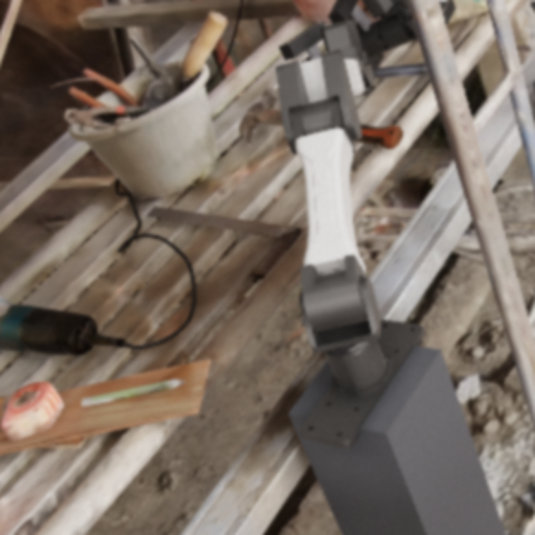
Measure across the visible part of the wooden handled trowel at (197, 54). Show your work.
True span ≈ 13.9 cm
Endpoints: (180, 83), (221, 15)
Span in pixels = √((221 - 180)² + (83 - 15)²) = 79 px
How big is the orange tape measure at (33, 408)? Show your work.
True span ≈ 7.6 cm
Endpoints: (1, 424), (58, 396)
Span in pixels = √((58 - 1)² + (424 - 396)²) = 64 px
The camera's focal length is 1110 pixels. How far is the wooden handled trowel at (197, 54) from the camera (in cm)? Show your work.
Depth = focal length × true span / span in pixels = 1110 × 13.9 / 79 = 195.3 cm
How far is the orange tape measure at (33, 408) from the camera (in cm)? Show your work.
Depth = focal length × true span / span in pixels = 1110 × 7.6 / 64 = 131.8 cm
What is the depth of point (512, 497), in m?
2.299
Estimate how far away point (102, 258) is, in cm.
180.1
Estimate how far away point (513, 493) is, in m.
2.304
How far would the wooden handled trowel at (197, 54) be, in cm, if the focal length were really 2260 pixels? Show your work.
Depth = focal length × true span / span in pixels = 2260 × 13.9 / 79 = 397.6 cm
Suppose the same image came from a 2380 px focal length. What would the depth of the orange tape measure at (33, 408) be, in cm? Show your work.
Depth = focal length × true span / span in pixels = 2380 × 7.6 / 64 = 282.6 cm
